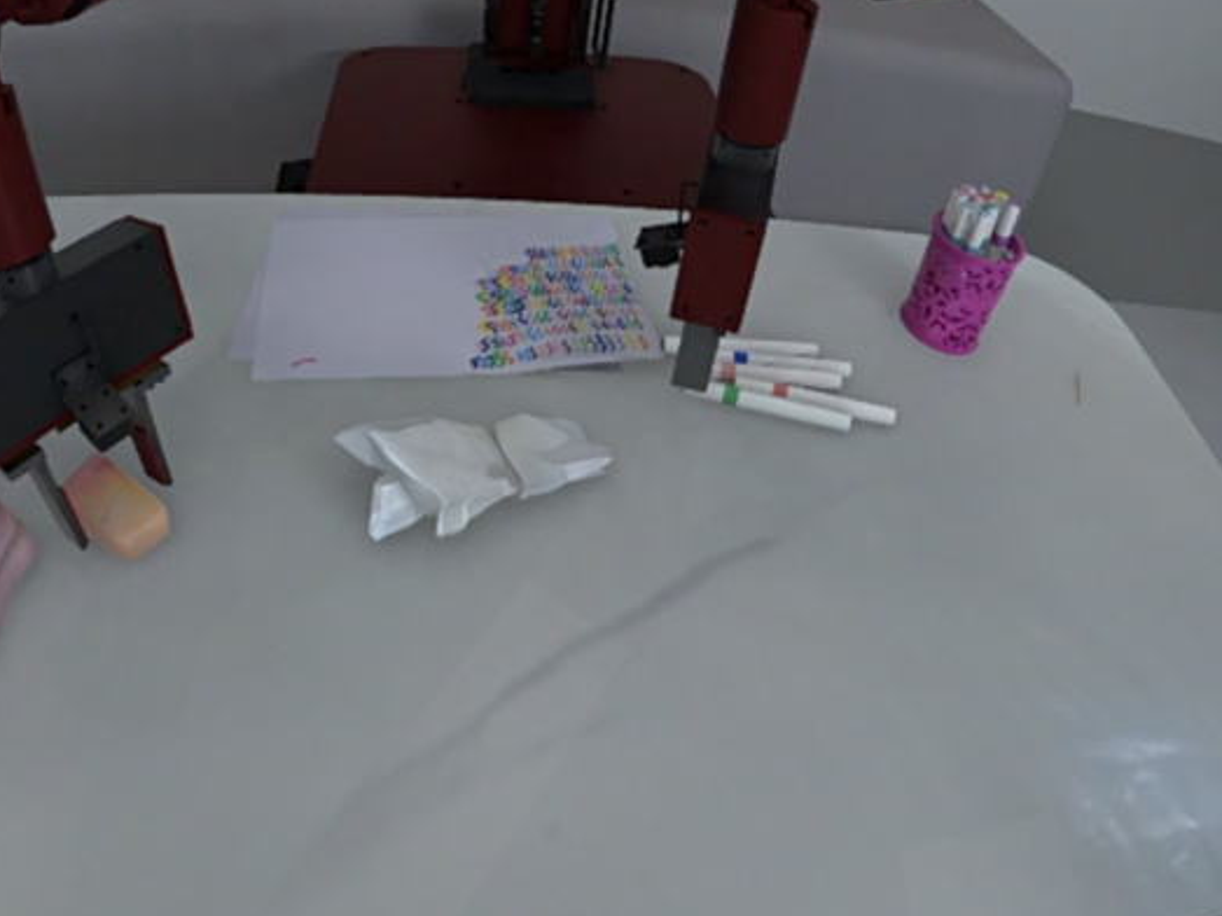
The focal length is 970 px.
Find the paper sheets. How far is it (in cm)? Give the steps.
Pixel: (543, 300)
Edge pixels: (250, 295), (635, 287)
Apparent size = sqrt((635 - 250)**2 + (295 - 287)**2) = 385 px
Real size ~ 31.0 cm
Distance = focal length * real size / apparent size = 970 * 31.0 / 385 = 78.1 cm
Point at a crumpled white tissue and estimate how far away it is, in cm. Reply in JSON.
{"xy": [456, 459], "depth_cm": 56.0}
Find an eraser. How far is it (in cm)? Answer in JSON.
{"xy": [113, 508], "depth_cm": 53.2}
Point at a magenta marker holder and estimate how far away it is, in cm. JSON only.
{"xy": [952, 283], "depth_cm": 76.0}
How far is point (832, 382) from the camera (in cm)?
73.2
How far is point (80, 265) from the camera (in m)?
0.46
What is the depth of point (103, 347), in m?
0.48
